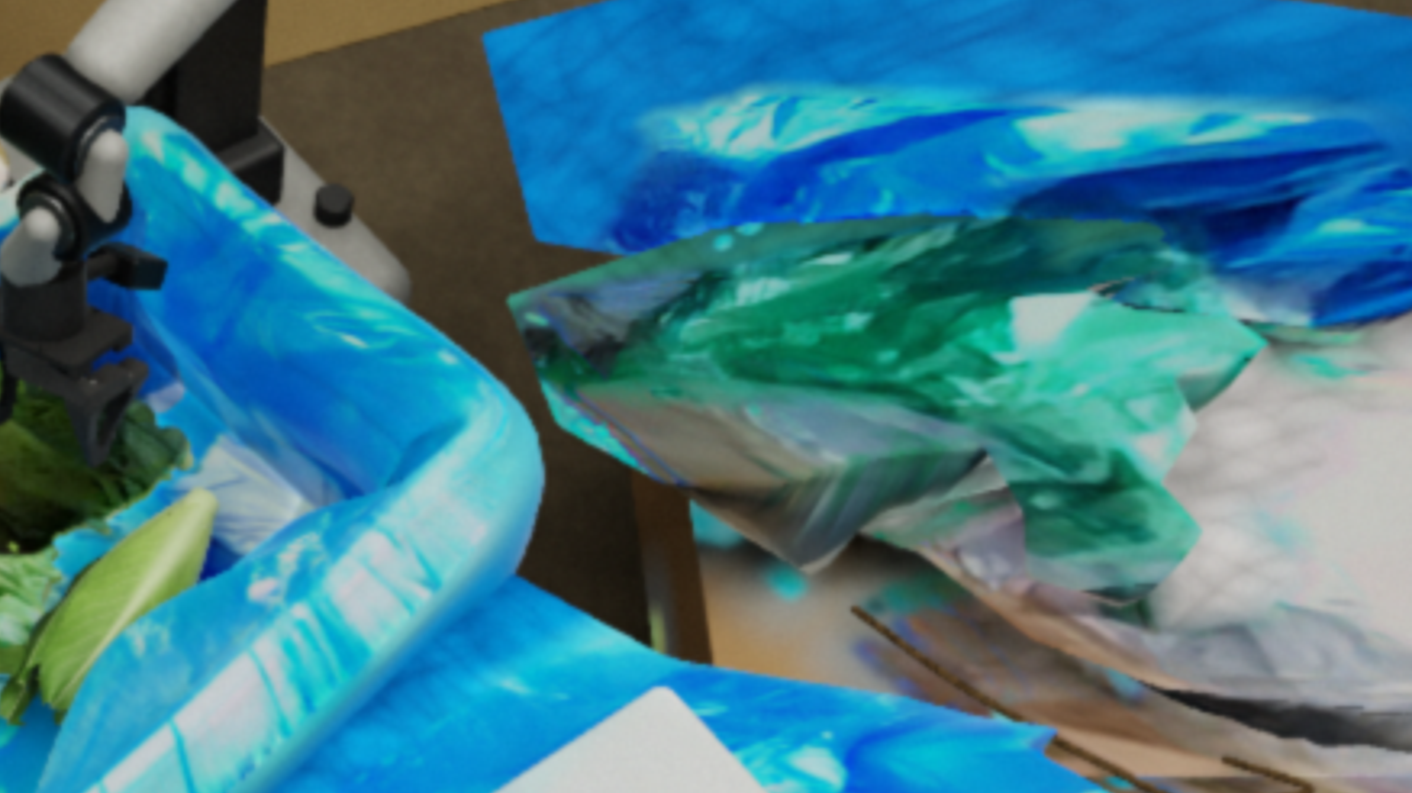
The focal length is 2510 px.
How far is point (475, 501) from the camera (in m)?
1.813
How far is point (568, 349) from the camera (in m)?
2.151
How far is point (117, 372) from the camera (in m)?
1.681
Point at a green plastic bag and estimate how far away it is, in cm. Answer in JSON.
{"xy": [897, 375], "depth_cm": 220.7}
